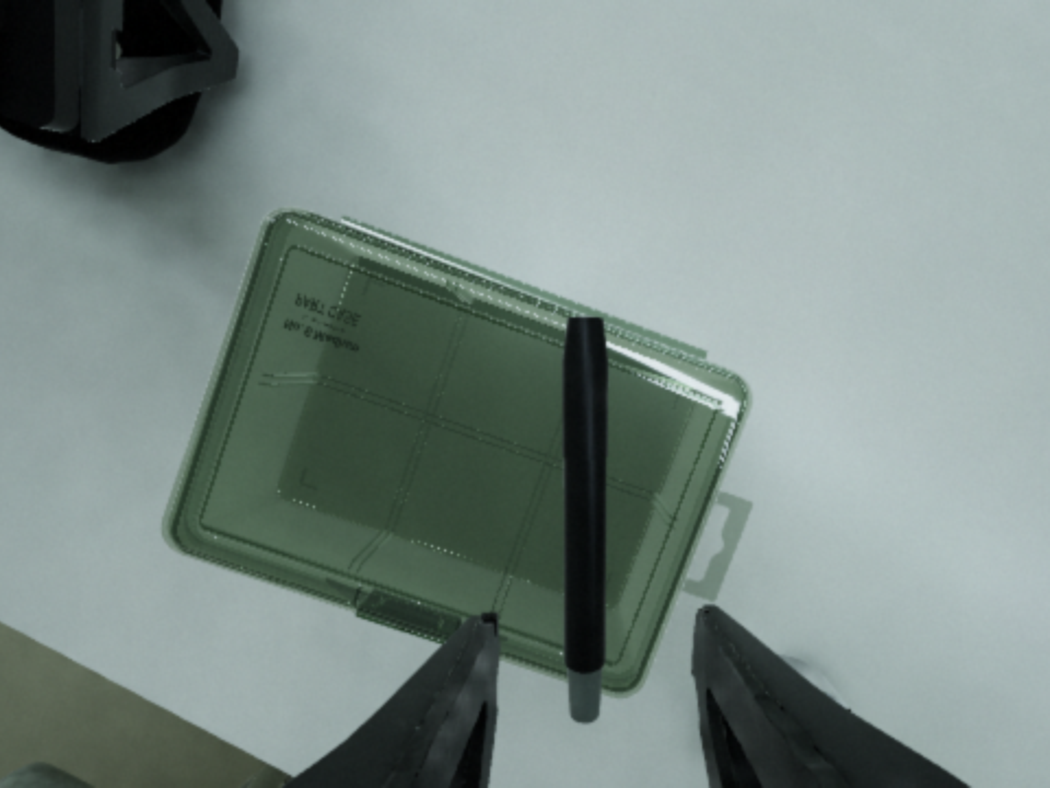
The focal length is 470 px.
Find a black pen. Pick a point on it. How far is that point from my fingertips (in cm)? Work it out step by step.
Where the fingertips would meet: pixel (595, 638), depth ≈ 9.1 cm
Black pen: pixel (591, 410), depth ≈ 13.4 cm
Forward = object depth − fingertip depth = 13.4 − 9.1 = 4.3 cm
Right of the fingertips ≈ -0.1 cm
Down from the fingertips ≈ -4.2 cm
Straight-line distance = √(forward² + right² + down²) = √(4.3² + (-0.1)² + (-4.2)²) = 6.0 cm
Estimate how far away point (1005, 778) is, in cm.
22.5
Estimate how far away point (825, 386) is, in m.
0.209
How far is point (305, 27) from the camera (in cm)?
19.1
